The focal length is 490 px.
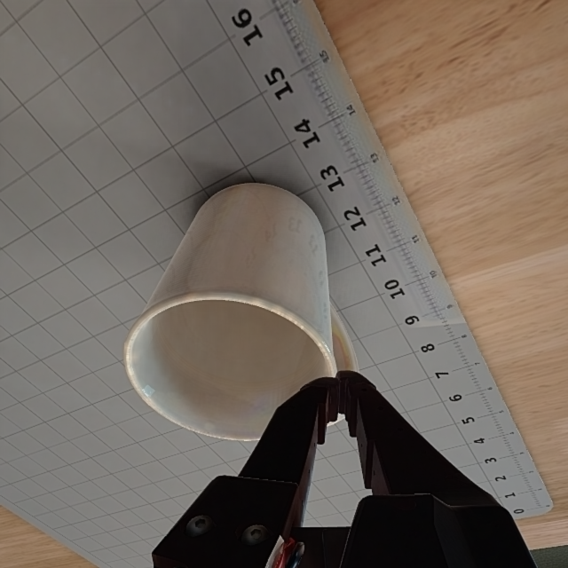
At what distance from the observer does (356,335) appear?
30.0 cm

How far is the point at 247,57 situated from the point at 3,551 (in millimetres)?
586

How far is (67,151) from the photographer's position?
9.57 inches

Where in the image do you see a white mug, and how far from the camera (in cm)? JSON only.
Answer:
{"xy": [250, 328], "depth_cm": 25.5}

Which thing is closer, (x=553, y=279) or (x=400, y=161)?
(x=400, y=161)

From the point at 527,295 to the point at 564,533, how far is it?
0.892 feet

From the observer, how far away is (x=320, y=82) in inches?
8.40

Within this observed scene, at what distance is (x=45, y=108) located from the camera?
23.1cm

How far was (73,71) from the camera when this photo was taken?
0.220 m

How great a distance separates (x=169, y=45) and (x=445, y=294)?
0.188m

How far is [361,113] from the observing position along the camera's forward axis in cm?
22.0

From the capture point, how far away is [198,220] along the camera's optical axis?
0.224 metres

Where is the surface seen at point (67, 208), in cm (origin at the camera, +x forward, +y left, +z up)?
(26.3, 11.6, 4.1)

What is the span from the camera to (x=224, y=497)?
9.2 cm

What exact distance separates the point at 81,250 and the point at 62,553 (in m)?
0.414

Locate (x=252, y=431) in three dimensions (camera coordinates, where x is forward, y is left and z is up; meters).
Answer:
(0.208, 0.013, -0.063)

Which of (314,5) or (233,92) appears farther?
(233,92)

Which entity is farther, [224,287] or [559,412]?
[559,412]
